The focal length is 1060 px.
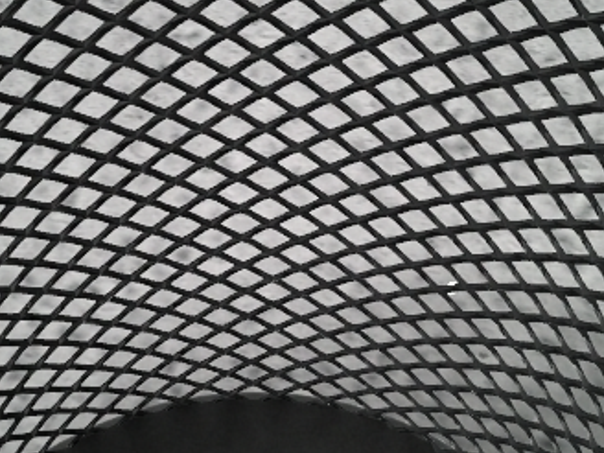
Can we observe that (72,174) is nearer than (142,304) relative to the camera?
No

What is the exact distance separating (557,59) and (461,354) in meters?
0.081

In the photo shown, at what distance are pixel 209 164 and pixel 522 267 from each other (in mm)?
96

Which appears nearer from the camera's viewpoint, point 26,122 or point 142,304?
point 142,304

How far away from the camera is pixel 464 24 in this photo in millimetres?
234

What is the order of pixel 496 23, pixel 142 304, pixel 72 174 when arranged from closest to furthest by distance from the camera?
pixel 496 23 → pixel 142 304 → pixel 72 174

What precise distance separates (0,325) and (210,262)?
3.7 centimetres

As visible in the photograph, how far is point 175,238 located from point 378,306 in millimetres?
75

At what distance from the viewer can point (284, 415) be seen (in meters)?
0.131

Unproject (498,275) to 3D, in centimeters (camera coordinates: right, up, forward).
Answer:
(3.4, -0.8, 18.5)

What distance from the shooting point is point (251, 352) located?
17.4 cm

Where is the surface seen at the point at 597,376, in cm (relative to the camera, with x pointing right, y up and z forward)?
(4.7, -2.4, 17.0)

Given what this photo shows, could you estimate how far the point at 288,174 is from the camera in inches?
4.11

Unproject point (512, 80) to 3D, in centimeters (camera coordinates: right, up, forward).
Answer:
(1.7, 1.2, 8.6)

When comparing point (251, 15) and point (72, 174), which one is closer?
point (251, 15)

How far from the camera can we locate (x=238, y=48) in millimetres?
229

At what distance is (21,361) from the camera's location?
0.173m

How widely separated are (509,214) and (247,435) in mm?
84

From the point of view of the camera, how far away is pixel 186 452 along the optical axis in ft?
0.419

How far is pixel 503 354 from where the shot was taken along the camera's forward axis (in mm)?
173

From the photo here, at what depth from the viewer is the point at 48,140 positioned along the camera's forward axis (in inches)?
3.84

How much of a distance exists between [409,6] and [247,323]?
0.312 feet

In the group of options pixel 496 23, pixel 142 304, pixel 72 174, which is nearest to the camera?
pixel 496 23
